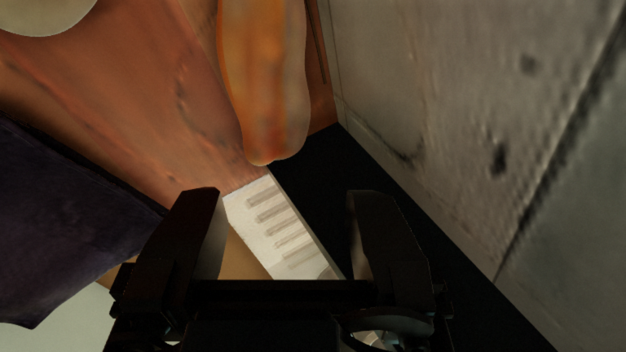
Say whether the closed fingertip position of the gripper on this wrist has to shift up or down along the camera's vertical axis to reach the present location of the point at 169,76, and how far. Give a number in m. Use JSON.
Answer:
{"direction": "up", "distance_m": 0.051}

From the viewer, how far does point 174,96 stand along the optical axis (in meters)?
0.155

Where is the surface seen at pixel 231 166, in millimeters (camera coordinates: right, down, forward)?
(-46, -5, 194)

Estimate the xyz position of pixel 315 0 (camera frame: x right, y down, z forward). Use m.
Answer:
(0.001, -0.079, 0.155)

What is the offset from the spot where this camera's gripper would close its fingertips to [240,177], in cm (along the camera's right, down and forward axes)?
(-3.3, -0.8, 6.4)

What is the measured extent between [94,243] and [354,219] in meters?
0.139

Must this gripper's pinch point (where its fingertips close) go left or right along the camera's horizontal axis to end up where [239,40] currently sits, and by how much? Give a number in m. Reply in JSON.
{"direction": "left", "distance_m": 0.018}

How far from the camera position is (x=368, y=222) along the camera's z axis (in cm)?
11.6

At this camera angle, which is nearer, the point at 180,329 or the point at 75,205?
the point at 180,329

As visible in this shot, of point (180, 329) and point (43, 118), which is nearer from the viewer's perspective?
point (180, 329)

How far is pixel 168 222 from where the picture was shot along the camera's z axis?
11.6 cm

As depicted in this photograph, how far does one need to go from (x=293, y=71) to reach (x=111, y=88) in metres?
0.075

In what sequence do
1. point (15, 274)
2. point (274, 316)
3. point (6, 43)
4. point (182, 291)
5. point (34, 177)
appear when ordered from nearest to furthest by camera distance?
point (274, 316) < point (182, 291) < point (6, 43) < point (34, 177) < point (15, 274)

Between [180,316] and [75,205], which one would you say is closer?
[180,316]

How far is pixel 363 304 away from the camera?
102mm

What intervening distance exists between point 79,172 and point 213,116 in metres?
0.061

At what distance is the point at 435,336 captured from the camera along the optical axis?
97 millimetres

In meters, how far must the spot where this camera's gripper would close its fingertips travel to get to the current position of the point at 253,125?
0.039

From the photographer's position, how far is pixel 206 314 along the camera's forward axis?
0.221ft

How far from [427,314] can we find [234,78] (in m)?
0.112

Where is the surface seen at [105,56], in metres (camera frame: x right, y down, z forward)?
(-0.080, -0.046, 0.133)

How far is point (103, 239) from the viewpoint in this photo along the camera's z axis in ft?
0.583

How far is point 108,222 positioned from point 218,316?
0.436 feet

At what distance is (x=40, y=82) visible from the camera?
0.129 m

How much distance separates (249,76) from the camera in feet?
0.454

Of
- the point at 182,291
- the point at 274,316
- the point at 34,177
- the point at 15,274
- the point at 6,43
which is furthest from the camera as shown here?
the point at 15,274

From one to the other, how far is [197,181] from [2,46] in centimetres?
9.6
